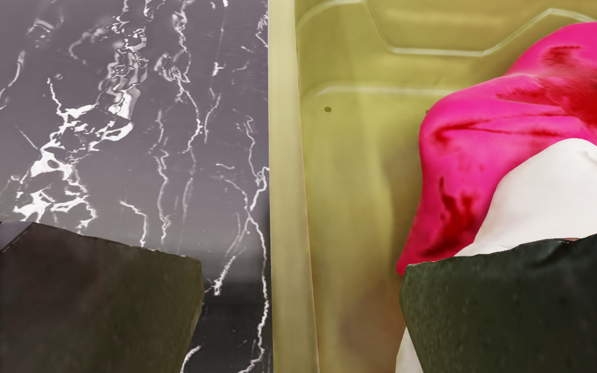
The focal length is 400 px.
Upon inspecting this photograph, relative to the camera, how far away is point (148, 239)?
0.843ft

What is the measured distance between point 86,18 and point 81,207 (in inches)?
7.83

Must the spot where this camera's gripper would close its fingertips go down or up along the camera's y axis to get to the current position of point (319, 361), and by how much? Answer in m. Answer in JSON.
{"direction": "down", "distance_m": 0.083}

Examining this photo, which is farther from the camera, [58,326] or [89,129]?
[89,129]

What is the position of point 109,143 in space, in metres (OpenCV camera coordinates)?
(-0.140, -0.032, 0.293)

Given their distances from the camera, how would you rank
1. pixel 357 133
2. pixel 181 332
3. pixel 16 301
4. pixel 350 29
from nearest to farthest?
pixel 16 301 < pixel 181 332 < pixel 350 29 < pixel 357 133

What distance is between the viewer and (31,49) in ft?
1.097

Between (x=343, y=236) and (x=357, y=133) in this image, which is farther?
(x=357, y=133)

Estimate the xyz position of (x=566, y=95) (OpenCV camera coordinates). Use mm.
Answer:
(147, -49, 216)

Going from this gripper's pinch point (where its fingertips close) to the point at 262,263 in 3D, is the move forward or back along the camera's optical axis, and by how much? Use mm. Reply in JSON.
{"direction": "forward", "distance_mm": 164}

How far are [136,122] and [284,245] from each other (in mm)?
263

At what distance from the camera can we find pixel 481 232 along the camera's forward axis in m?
0.176

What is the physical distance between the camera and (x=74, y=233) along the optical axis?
0.137ft

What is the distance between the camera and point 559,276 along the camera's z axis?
0.137 feet

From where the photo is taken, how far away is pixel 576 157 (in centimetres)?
16.1

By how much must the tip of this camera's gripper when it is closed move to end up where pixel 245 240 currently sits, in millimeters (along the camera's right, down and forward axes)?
(-37, 20, 172)

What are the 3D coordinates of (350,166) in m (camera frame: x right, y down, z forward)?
(0.039, -0.015, 0.298)

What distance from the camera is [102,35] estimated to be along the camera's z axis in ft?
1.151

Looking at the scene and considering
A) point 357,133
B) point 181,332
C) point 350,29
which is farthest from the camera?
point 357,133

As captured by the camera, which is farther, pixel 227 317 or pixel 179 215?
pixel 179 215

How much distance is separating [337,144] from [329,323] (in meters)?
0.136

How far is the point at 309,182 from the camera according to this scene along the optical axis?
0.286 metres

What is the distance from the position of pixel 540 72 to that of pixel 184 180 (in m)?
0.245

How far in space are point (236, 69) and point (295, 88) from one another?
0.847 feet

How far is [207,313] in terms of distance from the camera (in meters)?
0.236

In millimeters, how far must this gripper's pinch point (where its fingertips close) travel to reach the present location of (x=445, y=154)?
144

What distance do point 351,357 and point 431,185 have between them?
0.108 m
